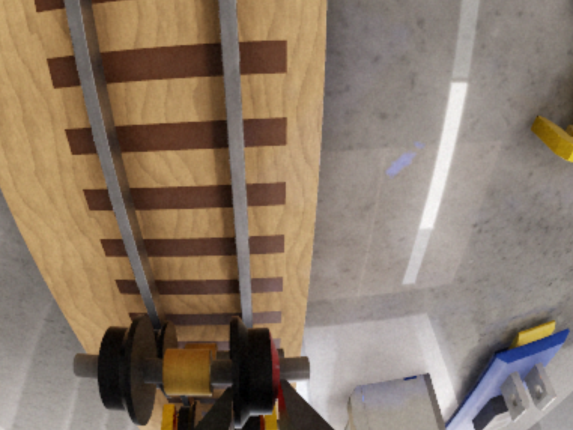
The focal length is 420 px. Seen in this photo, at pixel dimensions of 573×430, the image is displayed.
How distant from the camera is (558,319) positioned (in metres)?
0.239

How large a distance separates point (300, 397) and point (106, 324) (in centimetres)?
11.3

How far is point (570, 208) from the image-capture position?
16.5 cm

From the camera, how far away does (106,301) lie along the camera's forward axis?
6.20 inches

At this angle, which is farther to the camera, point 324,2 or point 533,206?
point 533,206

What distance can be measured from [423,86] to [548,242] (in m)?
0.120

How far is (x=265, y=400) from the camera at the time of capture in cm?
9.5

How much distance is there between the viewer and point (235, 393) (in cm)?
9.0

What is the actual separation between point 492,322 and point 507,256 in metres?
0.061

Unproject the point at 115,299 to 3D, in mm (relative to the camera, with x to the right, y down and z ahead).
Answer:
(-68, 36, 157)

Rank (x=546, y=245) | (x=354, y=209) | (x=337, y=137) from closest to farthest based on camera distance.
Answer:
(x=337, y=137)
(x=354, y=209)
(x=546, y=245)

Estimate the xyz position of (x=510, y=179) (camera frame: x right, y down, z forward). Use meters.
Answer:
(0.088, -0.011, 0.147)

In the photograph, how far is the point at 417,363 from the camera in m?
0.238

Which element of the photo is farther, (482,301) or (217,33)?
(482,301)

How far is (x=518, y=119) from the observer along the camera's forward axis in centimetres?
12.9

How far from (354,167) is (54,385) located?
239mm

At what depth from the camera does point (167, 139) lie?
0.364 ft
